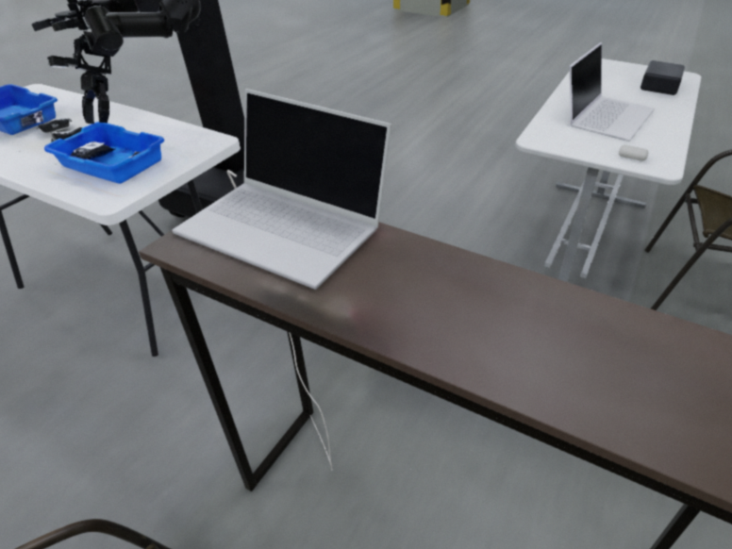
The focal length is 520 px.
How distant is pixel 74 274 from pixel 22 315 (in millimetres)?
293

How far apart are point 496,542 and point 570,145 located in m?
1.401

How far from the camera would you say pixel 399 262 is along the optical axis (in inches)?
41.37

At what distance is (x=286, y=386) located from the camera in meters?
2.027

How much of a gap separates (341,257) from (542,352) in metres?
0.432

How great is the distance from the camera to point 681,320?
2.935ft

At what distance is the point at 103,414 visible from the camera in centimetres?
197.4

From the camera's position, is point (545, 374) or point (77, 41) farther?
point (77, 41)

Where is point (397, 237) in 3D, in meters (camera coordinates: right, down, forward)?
(0.070, -0.081, 1.118)

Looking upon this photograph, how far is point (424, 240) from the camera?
1107mm

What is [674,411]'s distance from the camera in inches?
29.56

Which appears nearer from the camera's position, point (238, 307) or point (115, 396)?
point (238, 307)

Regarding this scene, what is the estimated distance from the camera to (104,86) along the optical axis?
1765mm

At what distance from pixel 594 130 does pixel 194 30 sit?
1.752 metres

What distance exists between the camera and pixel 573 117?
201.7 centimetres

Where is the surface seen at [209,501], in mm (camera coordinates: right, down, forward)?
(-494, 724, 1692)

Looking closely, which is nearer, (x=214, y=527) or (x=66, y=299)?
(x=214, y=527)
